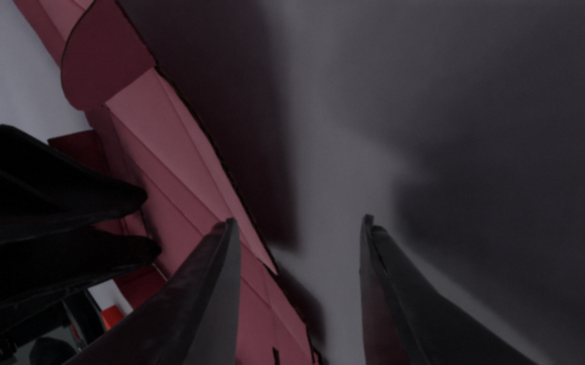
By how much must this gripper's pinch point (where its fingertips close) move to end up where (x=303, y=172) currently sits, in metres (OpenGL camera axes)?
(0.000, 0.007, -0.036)

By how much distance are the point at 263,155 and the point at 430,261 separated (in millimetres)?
65

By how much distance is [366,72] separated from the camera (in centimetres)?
13.3

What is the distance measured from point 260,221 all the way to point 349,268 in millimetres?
47

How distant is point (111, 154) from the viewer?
0.330 m

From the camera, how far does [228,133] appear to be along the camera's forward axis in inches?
8.03

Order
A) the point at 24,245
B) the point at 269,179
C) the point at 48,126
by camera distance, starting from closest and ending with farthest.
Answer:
1. the point at 269,179
2. the point at 24,245
3. the point at 48,126

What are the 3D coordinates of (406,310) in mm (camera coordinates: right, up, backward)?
(16, -18, -97)

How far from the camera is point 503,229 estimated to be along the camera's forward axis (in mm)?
118

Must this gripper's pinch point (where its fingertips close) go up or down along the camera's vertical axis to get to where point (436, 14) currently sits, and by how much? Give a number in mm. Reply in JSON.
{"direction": "up", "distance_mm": 32}

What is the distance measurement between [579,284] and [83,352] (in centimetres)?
7.5

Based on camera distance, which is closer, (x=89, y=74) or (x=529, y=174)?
(x=529, y=174)

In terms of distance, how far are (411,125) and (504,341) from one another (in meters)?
0.052

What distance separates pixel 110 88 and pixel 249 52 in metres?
0.037

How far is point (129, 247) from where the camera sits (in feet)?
1.080

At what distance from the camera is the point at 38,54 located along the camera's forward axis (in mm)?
396

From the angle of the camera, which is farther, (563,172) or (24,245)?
(24,245)

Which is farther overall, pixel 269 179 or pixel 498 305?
pixel 269 179

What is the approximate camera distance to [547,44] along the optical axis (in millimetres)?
94

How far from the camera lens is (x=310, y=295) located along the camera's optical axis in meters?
0.203

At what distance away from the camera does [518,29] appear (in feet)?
0.320

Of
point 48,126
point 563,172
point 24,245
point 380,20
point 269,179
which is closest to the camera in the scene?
point 563,172

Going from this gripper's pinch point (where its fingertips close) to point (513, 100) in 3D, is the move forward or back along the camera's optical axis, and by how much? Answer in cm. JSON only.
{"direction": "back", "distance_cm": 3.3}

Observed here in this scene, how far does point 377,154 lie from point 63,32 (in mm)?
161

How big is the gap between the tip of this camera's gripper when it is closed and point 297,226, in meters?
0.053

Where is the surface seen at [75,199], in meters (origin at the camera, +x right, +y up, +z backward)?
(-0.098, -0.008, -0.308)

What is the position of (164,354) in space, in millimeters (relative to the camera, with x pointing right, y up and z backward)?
(-16, -21, -84)
